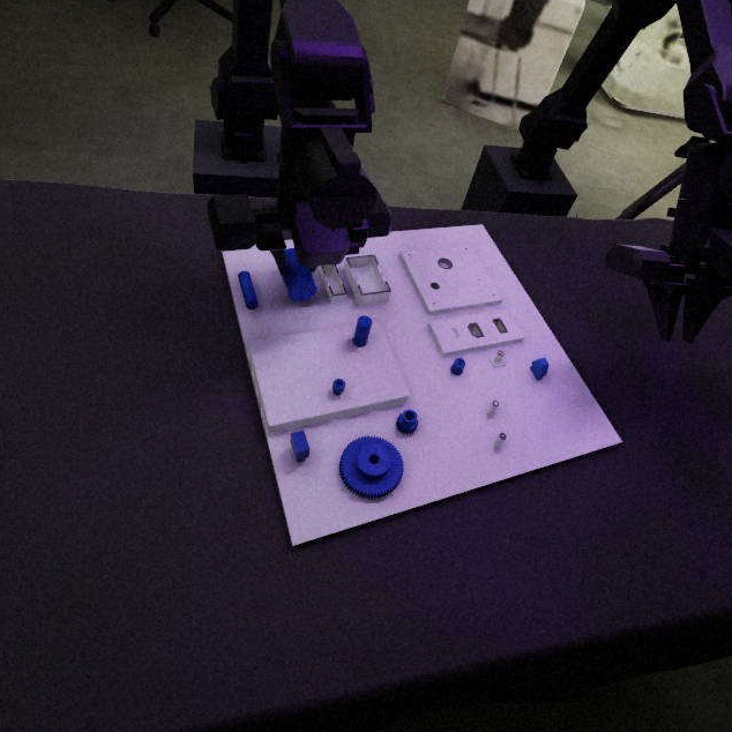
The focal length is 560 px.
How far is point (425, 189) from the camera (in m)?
2.189
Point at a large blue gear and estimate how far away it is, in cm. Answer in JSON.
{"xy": [366, 475], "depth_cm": 52.5}
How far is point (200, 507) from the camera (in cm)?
49.3
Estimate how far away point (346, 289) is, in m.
0.702
